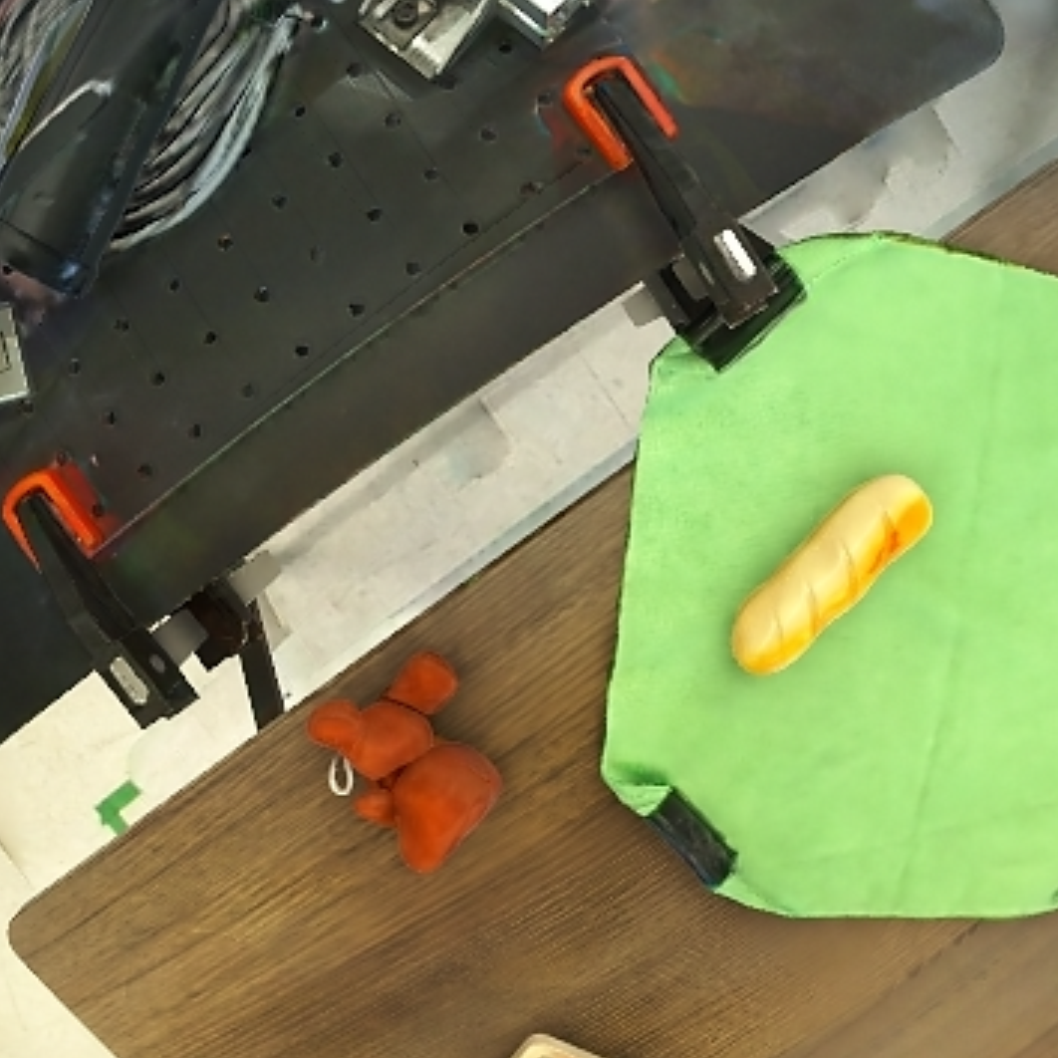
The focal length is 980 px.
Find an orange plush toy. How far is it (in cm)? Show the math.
Location: (401, 748)
Edges: (376, 699), (457, 851)
Span in the image = √((457 − 376)² + (851 − 699)²) = 172 px
Real span ≈ 6.6 cm
Depth = focal length × real span / span in the image = 980 × 6.6 / 172 = 37.6 cm
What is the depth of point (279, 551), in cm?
109.7
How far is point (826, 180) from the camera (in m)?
1.05
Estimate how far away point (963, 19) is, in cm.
34.5
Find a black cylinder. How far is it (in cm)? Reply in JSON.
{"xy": [85, 118], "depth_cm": 28.2}
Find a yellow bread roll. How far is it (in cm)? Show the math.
Location: (823, 590)
Edges: (740, 663), (914, 482)
Span in the image = √((914 − 740)² + (663 − 482)²) = 251 px
Real span ≈ 9.8 cm
Depth = focal length × real span / span in the image = 980 × 9.8 / 251 = 38.3 cm
